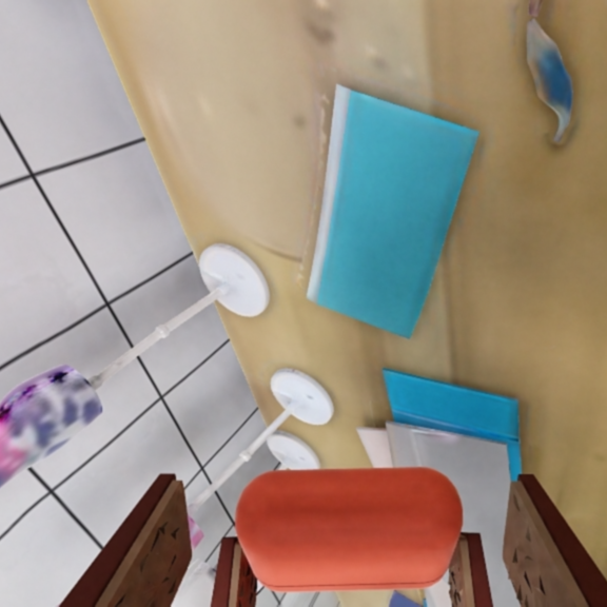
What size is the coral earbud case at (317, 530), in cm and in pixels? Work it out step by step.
Physical span ≈ 5.2 cm
Opposite edges: (236, 532), (461, 527)
Span in pixels = sqrt((461 - 236)^2 + (532 - 527)^2) = 225 px
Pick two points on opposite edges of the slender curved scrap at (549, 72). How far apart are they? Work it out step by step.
Physical span ≈ 4.1 cm
Opposite edges: (531, 19), (567, 126)
Span in pixels = sqrt((567 - 531)^2 + (126 - 19)^2) = 113 px
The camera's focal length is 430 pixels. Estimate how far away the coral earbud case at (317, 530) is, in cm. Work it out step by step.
Depth = focal length * physical span / span in pixels = 430 * 5.2 / 225 = 9.9 cm
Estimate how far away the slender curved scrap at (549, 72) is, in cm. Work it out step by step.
Depth = focal length * physical span / span in pixels = 430 * 4.1 / 113 = 15.6 cm
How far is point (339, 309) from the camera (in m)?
0.290
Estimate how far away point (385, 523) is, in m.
0.098
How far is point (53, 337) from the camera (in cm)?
29.9
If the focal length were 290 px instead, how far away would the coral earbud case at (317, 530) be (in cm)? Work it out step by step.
Depth = focal length * physical span / span in pixels = 290 * 5.2 / 225 = 6.7 cm
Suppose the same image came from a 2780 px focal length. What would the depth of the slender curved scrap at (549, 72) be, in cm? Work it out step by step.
Depth = focal length * physical span / span in pixels = 2780 * 4.1 / 113 = 100.9 cm
